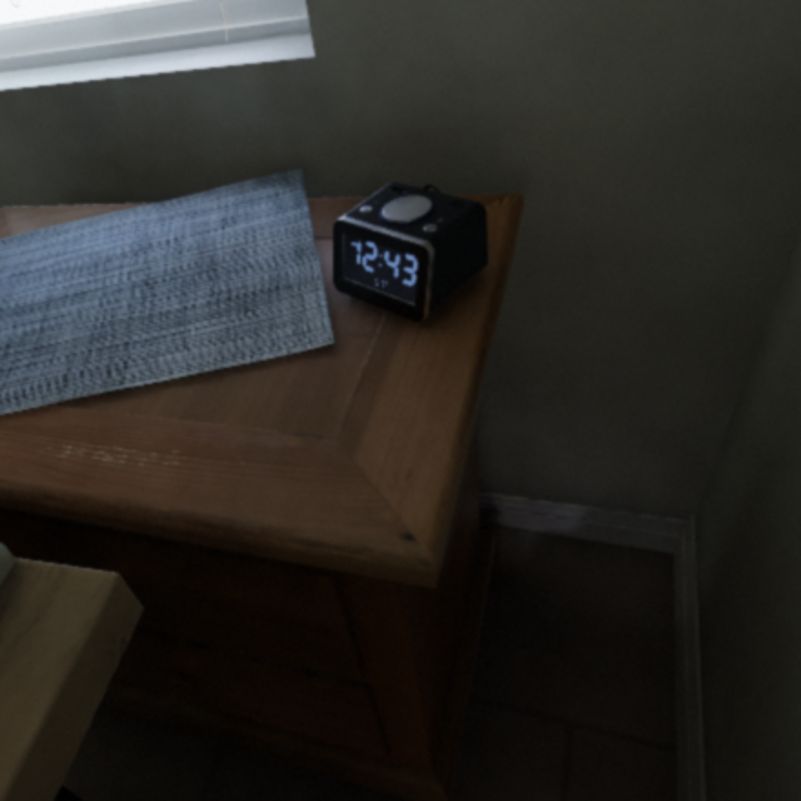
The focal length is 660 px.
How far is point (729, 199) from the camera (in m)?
0.644
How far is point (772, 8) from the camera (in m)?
0.531
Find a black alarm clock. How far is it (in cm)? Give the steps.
Pixel: (406, 263)
Edge pixels: (333, 234), (482, 270)
Size in the image = sqrt((482 - 333)^2 + (270 - 234)^2) = 153 px
Actual size: about 12.4 cm
Depth = focal length * actual size / size in the image = 660 * 12.4 / 153 = 53.5 cm
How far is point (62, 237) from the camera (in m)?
0.753
